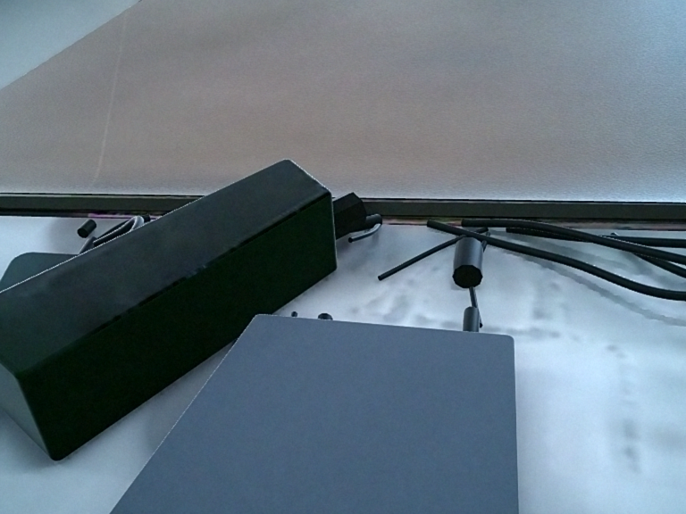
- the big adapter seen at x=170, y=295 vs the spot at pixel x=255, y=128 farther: The spot at pixel x=255, y=128
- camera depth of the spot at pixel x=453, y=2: 94.0 cm
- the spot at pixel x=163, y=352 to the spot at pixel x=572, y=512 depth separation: 7.6 cm
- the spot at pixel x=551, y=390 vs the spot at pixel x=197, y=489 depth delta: 6.8 cm
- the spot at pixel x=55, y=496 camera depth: 33.9 cm
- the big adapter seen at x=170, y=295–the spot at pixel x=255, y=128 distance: 32.7 cm
